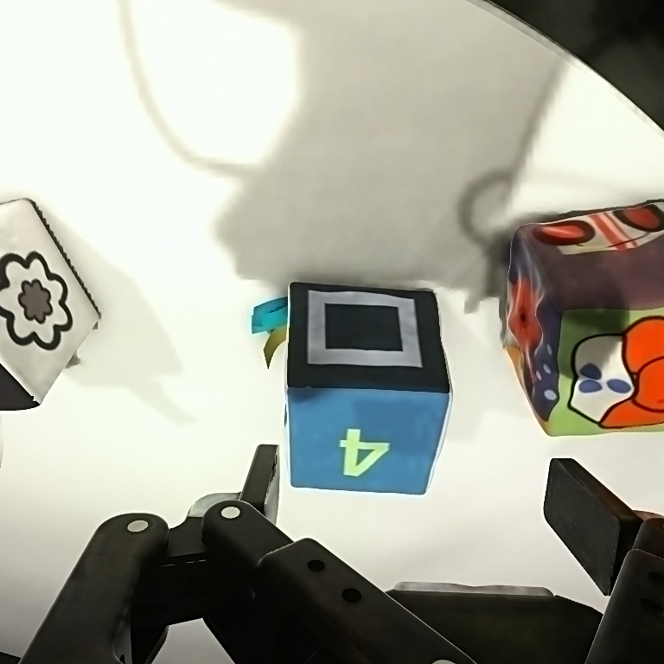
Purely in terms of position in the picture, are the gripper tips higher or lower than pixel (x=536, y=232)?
Lower.
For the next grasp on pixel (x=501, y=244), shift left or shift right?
Right.
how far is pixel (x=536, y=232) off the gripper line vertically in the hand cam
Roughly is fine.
3 inches up.
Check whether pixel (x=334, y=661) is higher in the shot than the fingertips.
No.
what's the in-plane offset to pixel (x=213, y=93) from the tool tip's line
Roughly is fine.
3 inches to the left, then 5 inches up.
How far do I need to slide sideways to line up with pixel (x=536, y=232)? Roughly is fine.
3 inches to the right.
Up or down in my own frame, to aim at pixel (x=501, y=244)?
Up.
